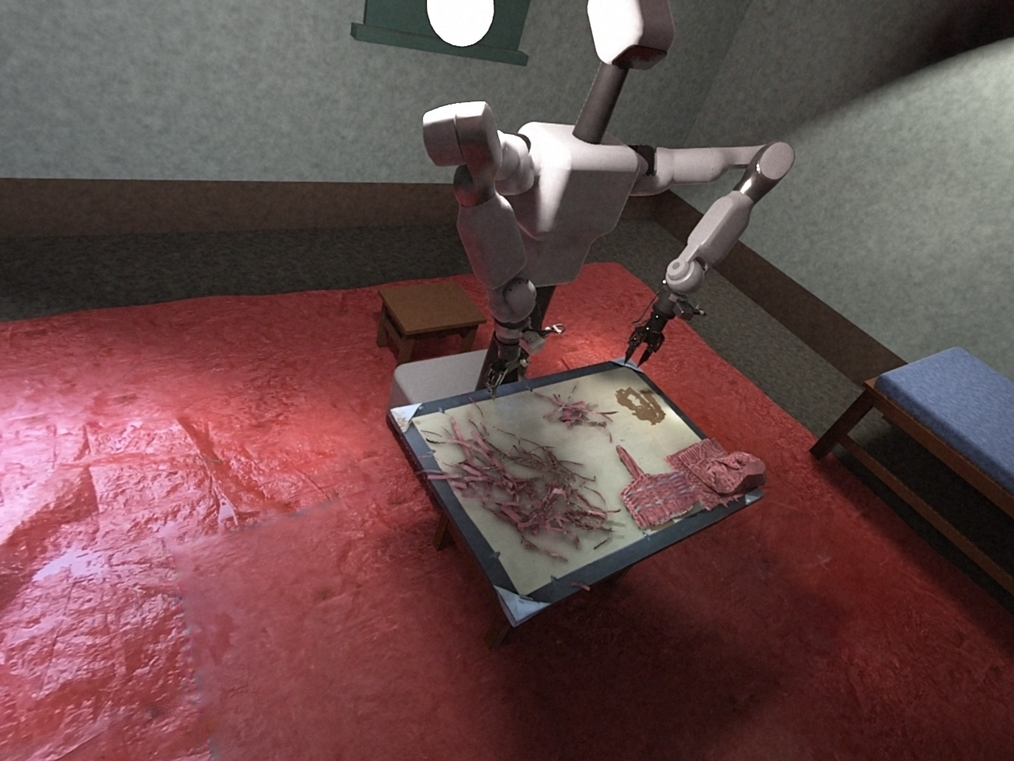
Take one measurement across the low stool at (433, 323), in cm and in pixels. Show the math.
Physical size ≈ 45.4 cm
Edges: (377, 329), (487, 318)
Size in pixels = sqrt((487 - 377)^2 + (329 - 318)^2) = 111 px
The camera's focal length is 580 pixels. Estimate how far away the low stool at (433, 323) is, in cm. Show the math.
Distance from the camera = focal length * physical size / size in pixels = 580 * 45.4 / 111 = 237.2 cm
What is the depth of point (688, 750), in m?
1.576
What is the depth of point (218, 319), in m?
2.273
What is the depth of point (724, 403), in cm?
283.4
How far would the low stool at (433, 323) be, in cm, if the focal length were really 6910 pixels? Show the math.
Distance from the camera = focal length * physical size / size in pixels = 6910 * 45.4 / 111 = 2826.3 cm
